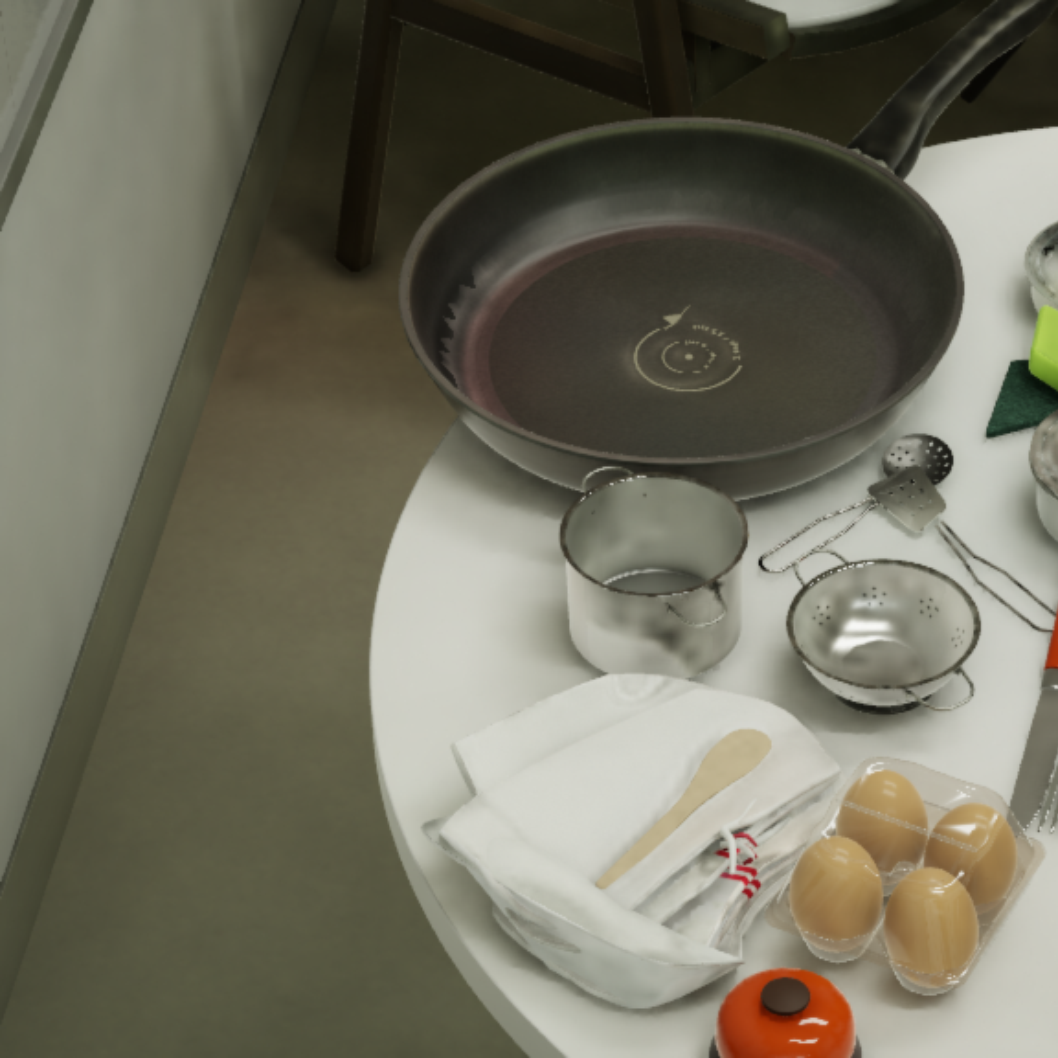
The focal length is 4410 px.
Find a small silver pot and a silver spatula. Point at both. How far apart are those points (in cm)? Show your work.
Small silver pot: pixel (660, 601), depth ≈ 223.5 cm
Silver spatula: pixel (873, 491), depth ≈ 237.7 cm
Gap across the image ≈ 12.7 cm
Depth gap = 237.7 − 223.5 = 14.2 cm
Straight-line distance = √(gap across the image² + depth gap²) = √(12.7² + 14.2²) = 19.1 cm
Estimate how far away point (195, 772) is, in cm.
327.1
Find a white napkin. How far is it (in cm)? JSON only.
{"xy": [601, 781], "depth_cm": 218.0}
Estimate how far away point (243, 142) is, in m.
3.695
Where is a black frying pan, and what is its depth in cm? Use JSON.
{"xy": [607, 333], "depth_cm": 248.6}
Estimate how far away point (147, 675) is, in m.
3.352
